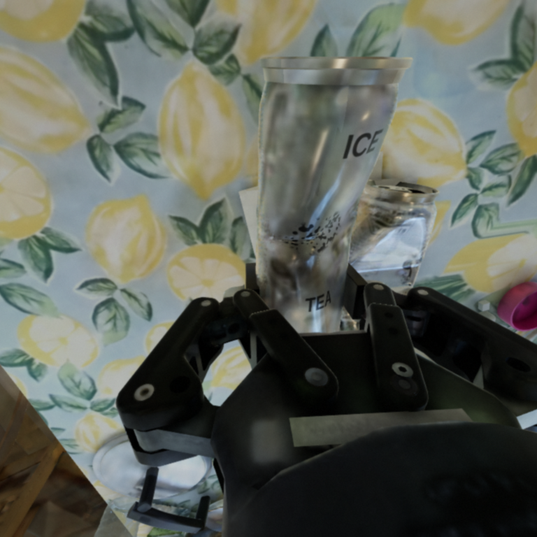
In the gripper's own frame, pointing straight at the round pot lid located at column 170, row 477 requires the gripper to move down.
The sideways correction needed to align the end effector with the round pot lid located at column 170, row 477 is 5.9 inches to the left.
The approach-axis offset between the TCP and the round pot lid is 2.4 inches.
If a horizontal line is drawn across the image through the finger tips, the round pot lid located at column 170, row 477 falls below it.
